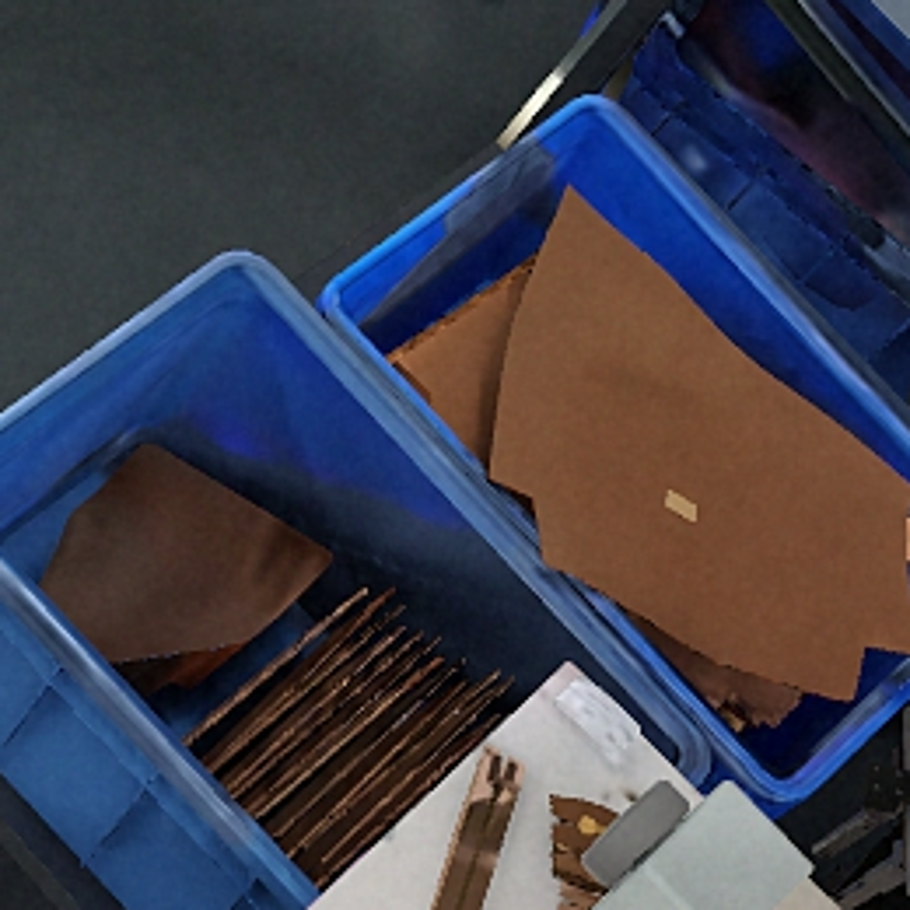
<question>What's the actual width of the brown panel at pixel column 628, row 418? Reply in plain English.</question>
<answer>Around 0.35 meters, I'd say.</answer>
<question>Between the grey sewing machine handwheel at pixel column 631, row 845 and the brown panel at pixel column 628, row 418, which is further from where the shot was taken? Reply in plain English.</question>
<answer>The brown panel, it's more distant.</answer>
